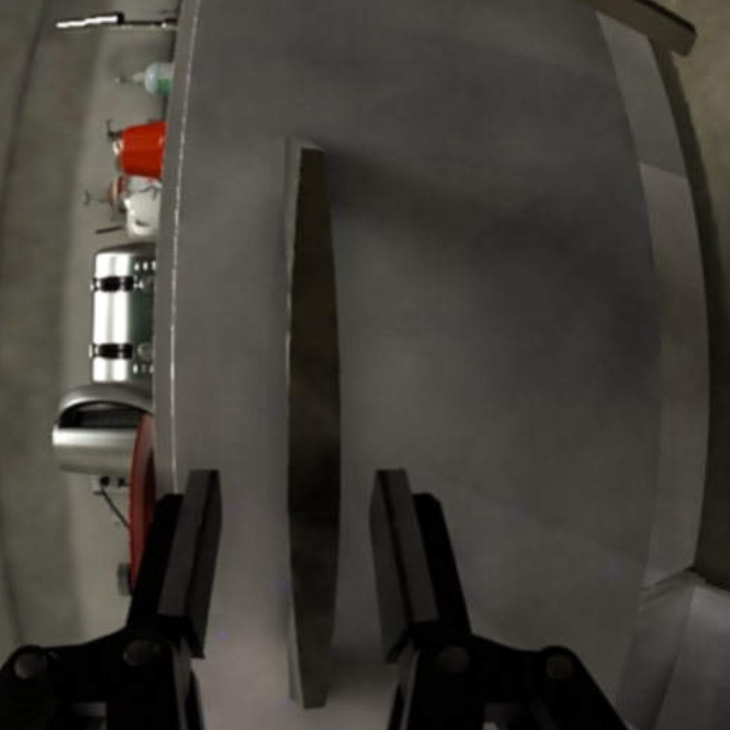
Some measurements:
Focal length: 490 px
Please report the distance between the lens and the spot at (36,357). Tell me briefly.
92.0 cm or so.
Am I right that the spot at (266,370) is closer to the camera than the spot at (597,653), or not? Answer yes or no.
Yes
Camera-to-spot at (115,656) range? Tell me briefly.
Around 6.2 cm.
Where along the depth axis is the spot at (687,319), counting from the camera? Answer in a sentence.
The spot at (687,319) sits about 65.7 cm away.
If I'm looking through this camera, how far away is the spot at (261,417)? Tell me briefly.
Looks like 13.4 cm.
